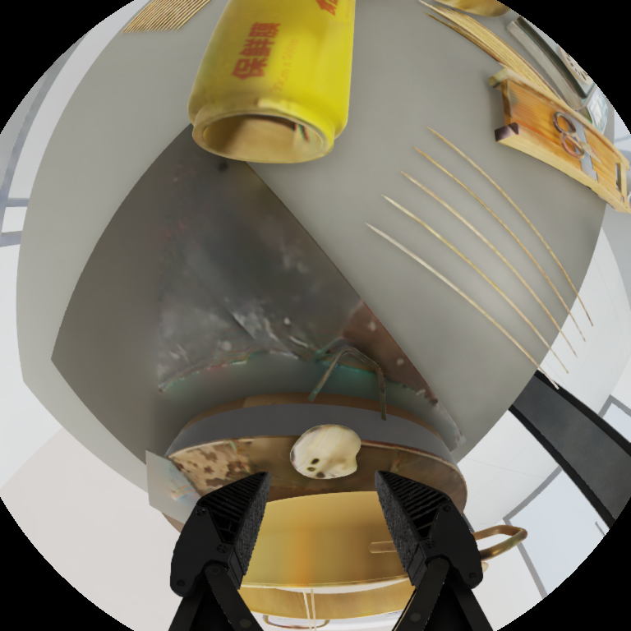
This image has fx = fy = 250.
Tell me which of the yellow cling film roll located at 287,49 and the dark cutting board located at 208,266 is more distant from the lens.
the dark cutting board
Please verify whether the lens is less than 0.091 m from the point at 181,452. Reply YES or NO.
NO
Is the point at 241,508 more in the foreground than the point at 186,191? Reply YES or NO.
YES
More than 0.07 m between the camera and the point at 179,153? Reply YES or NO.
YES
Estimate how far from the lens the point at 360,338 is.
0.209 m
